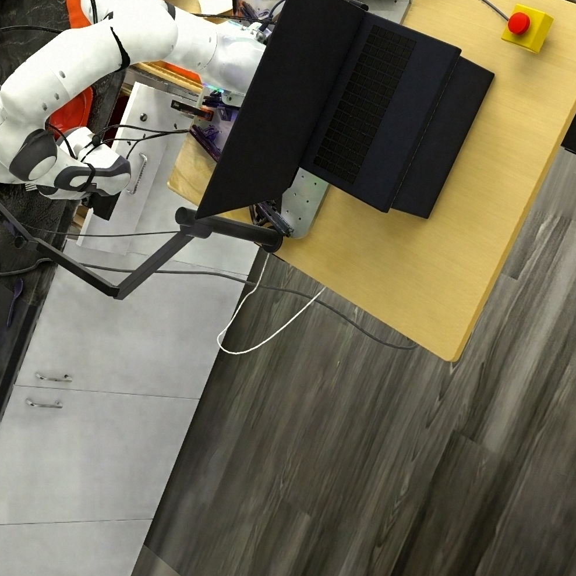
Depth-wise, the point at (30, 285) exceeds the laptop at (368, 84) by 0.9 m.
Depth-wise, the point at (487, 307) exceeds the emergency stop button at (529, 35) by 1.1 m.
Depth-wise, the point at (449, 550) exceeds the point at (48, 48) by 0.9 m.
